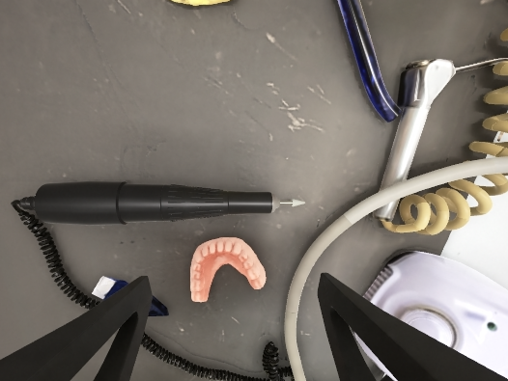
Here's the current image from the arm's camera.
wrist view, how much up or down to line the jaws with the light grey hose located at (458, 171), in inches? Answer in JSON. Positive means down.
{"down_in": -1.4}
wrist view, how much up or down to line the jaws with the black coiled cord located at (270, 370), in inches? Answer in JSON. Use signs: + is down.
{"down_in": 5.6}
wrist view, how much up or down to line the jaws with the blue toothbrush located at (370, 75), in inches? Answer in JSON. Use signs: + is down.
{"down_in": -3.6}
wrist view, how much up or down to line the jaws with the black rotary handpiece located at (101, 204), in inches? Answer in JSON. Positive means down.
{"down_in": -0.7}
wrist view, how much up or down to line the jaws with the spot at pixel (26, 14), in inches? Answer in JSON. Positive means down.
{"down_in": -4.8}
